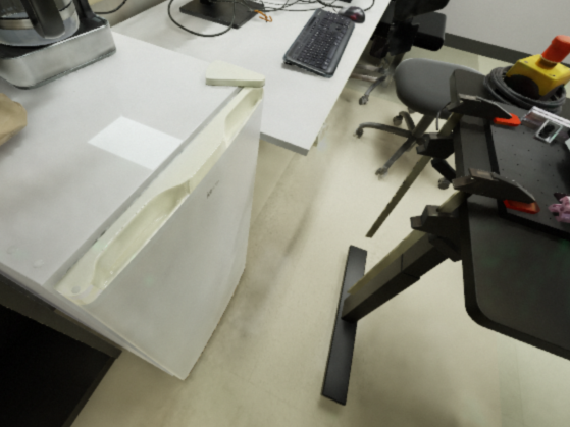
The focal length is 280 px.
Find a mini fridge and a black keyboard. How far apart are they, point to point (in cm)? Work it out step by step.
Mini fridge: at (160, 260), depth ~ 39.1 cm
Black keyboard: at (316, 50), depth ~ 87.6 cm
Offset across the image ~ 67.7 cm
Depth offset = 87.6 - 39.1 = 48.5 cm
Distance = sqrt(offset across the image**2 + depth offset**2) = sqrt(67.7**2 + 48.5**2) = 83.3 cm
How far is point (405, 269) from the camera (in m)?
0.690
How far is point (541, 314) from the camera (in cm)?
30.5
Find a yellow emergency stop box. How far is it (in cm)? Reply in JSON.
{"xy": [551, 73], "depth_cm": 51.4}
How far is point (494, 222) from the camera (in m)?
0.375
